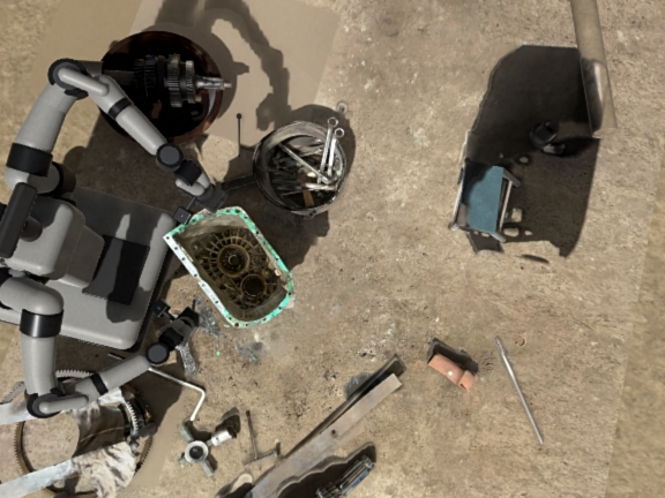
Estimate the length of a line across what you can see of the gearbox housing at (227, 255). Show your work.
True size ≈ 38.2 cm
Endpoints: (196, 214), (274, 316)
Size in pixels = √((274 − 196)² + (316 − 214)²) = 128 px
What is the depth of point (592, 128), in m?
2.539
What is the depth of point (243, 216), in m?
1.840
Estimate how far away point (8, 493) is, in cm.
173.0
